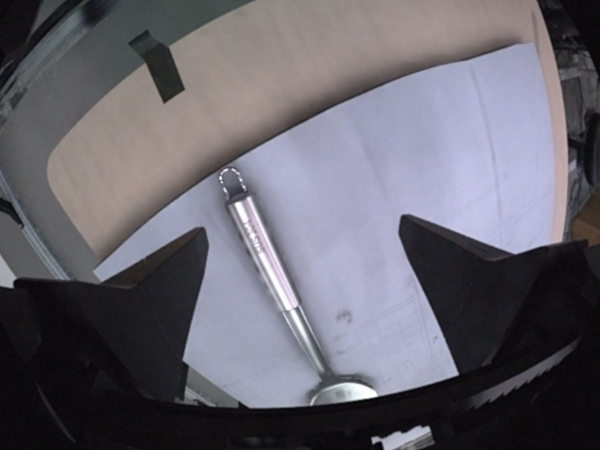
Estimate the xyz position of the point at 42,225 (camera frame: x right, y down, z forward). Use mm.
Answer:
(-1075, -5, 724)

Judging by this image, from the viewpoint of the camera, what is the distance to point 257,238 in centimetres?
17.6

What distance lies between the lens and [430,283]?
0.091 meters

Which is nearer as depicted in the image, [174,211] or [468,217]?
[174,211]

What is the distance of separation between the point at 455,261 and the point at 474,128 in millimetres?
180

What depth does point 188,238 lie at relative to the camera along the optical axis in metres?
0.093

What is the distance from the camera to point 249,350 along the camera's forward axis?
23.8 cm

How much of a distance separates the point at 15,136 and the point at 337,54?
49.28 inches

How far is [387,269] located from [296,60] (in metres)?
0.189

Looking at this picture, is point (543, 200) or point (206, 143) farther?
point (543, 200)

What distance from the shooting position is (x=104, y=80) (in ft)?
1.969

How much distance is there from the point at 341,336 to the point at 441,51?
291 millimetres

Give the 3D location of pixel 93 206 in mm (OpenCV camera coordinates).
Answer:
(-175, -16, 176)

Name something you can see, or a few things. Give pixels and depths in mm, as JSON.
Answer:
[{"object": "spatula", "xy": [274, 267], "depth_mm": 186}]

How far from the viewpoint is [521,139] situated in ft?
0.658

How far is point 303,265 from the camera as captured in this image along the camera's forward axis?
0.209 metres

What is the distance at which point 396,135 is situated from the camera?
0.591 feet

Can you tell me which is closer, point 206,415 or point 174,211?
point 206,415
